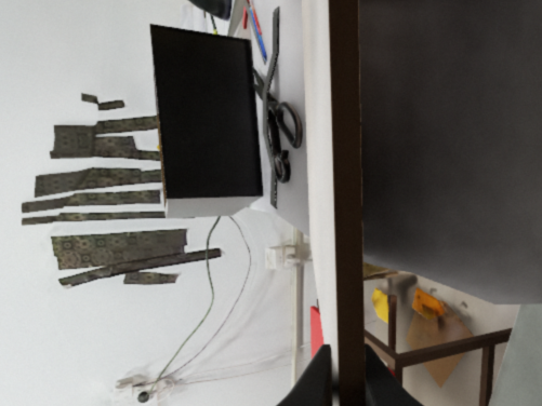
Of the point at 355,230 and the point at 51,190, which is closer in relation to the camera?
the point at 355,230

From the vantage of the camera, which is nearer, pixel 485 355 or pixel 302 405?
pixel 302 405

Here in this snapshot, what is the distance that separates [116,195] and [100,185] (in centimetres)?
5.7

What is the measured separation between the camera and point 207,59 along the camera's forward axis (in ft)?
2.182

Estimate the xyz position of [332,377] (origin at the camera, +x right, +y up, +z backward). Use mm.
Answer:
(18, -48, -97)

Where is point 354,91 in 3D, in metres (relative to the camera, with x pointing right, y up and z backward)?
(0.018, 0.022, -0.077)

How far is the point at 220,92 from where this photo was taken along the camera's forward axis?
663 millimetres

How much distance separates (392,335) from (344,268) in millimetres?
1396

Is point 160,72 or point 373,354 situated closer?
point 373,354

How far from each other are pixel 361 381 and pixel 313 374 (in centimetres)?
1.2

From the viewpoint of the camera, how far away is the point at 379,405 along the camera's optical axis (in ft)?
0.211

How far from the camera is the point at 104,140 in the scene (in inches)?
55.58

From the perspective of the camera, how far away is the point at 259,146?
66.7 cm

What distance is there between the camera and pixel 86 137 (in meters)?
1.400

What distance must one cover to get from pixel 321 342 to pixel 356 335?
3.898ft

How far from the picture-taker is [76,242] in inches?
55.52

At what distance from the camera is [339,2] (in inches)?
3.03
